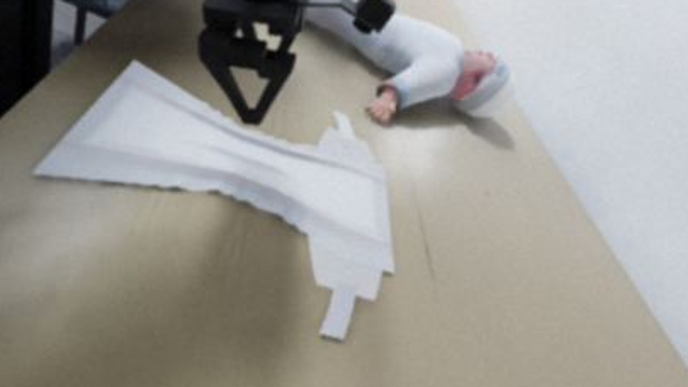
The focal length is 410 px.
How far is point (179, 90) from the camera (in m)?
0.457
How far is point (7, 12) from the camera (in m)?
0.665
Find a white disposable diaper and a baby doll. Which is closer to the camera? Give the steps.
White disposable diaper: at (135, 131), depth ≈ 38.4 cm
Baby doll: at (425, 70), depth ≈ 67.4 cm
Comparison: 38.4 < 67.4
Answer: white disposable diaper
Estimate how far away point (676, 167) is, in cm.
65.0
